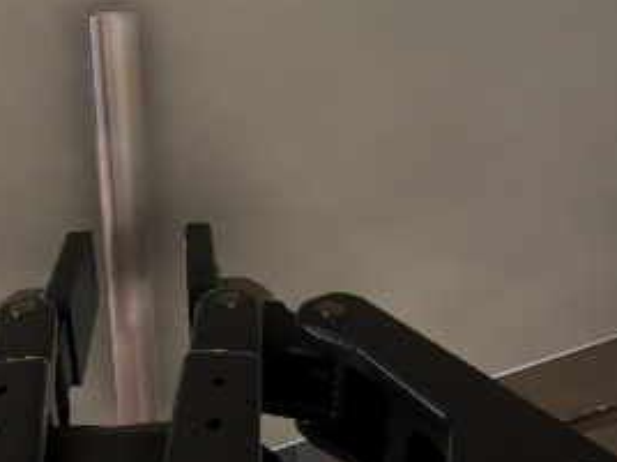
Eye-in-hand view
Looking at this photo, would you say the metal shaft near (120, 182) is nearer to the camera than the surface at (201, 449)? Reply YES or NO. NO.
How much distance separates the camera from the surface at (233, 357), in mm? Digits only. 100
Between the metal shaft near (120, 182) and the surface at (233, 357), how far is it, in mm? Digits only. 72
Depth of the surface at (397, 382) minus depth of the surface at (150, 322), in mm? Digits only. -72
